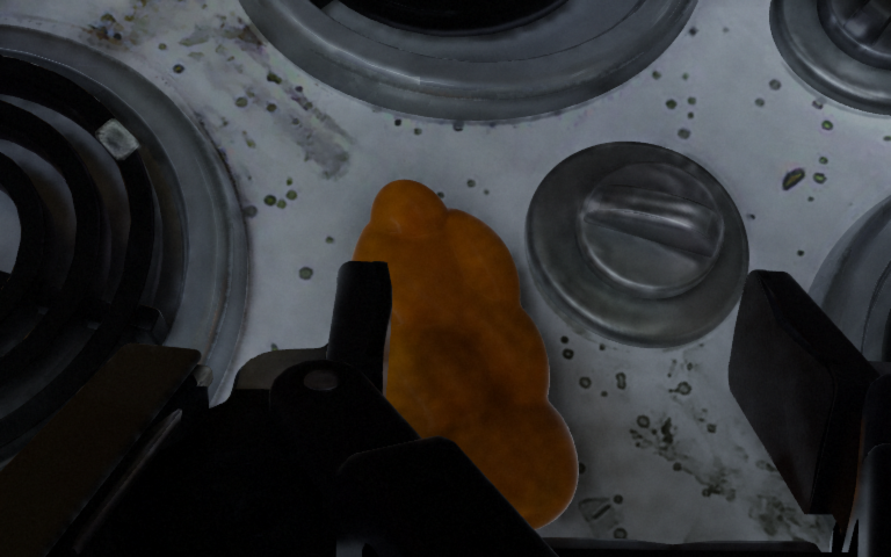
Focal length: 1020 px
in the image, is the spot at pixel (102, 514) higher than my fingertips No
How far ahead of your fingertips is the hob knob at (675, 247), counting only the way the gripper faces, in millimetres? 60 mm
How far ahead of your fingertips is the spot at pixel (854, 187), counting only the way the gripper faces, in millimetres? 85 mm
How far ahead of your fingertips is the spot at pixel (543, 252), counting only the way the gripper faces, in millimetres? 67 mm
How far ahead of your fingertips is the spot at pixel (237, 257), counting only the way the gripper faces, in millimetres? 62 mm
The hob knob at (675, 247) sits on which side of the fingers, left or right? Right
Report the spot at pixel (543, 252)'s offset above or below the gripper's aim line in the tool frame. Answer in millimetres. 18 mm down
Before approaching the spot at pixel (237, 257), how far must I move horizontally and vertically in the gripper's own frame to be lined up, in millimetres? 64 mm left; 16 mm down
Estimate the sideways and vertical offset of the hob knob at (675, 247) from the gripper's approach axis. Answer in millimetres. 36 mm right; 14 mm down
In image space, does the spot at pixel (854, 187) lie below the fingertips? No
